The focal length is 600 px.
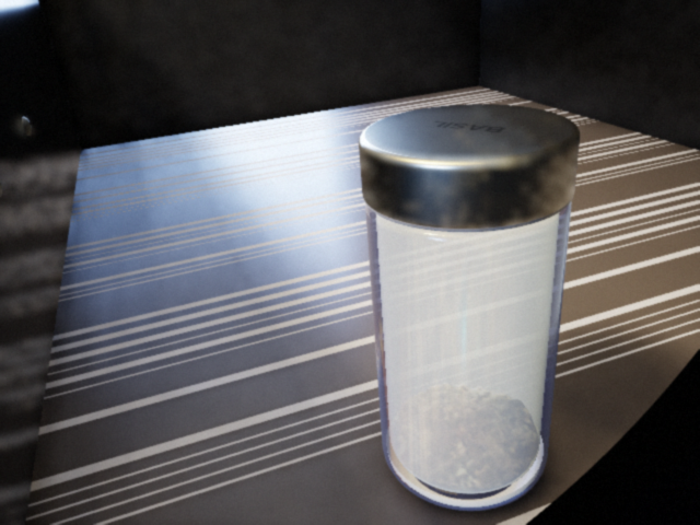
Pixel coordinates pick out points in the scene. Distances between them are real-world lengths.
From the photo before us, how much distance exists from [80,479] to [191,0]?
416 mm

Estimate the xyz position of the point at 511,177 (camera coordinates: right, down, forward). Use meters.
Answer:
(0.029, -0.015, 0.107)

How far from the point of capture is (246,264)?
0.933 ft

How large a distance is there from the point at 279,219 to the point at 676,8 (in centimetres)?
27.6

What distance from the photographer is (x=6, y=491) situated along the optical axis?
5.88 inches

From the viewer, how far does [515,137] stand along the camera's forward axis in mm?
116

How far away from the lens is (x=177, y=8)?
481 millimetres

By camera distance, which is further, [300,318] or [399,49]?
[399,49]

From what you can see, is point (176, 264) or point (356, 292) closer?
point (356, 292)

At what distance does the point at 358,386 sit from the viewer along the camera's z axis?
0.20 m

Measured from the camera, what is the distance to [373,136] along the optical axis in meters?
0.12

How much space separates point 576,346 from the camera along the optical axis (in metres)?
0.21

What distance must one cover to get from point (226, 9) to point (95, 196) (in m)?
0.20

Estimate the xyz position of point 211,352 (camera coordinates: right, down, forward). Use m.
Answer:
(-0.051, 0.033, 0.221)

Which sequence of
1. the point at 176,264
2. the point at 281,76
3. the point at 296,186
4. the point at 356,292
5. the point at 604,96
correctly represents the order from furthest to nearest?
the point at 281,76 → the point at 604,96 → the point at 296,186 → the point at 176,264 → the point at 356,292

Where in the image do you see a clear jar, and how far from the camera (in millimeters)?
[434, 373], 129 millimeters

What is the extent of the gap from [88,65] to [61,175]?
0.517 ft

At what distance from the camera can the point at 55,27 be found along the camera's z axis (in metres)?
0.46
